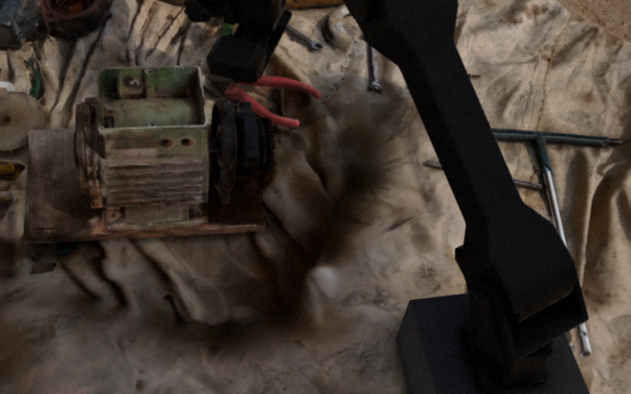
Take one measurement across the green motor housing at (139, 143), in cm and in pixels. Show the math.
Physical size ≈ 18.9 cm
Endpoints: (135, 66), (144, 237)
Size in the image = sqrt((144 - 135)^2 + (237 - 66)^2) = 171 px
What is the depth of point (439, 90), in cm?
61.9
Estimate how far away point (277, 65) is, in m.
1.037
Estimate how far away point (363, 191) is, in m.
0.936
